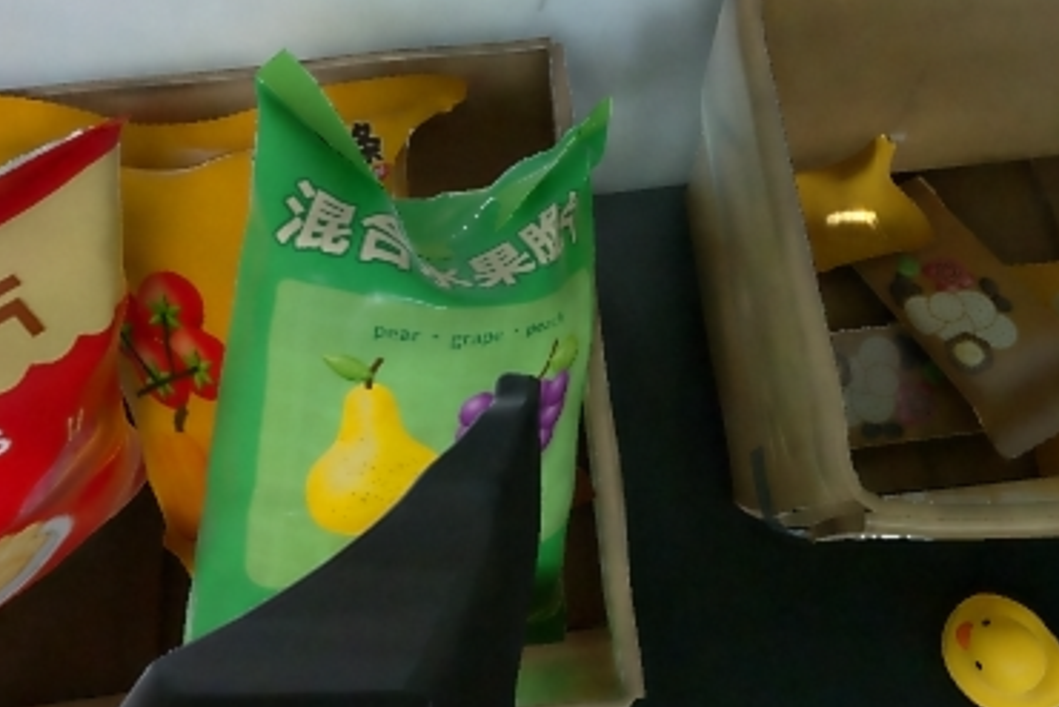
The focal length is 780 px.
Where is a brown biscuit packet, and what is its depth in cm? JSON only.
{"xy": [991, 324], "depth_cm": 34.3}
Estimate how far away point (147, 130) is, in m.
0.267
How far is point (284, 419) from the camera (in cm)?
19.0
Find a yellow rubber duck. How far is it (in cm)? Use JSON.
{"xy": [977, 645], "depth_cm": 31.2}
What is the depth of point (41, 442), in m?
0.208
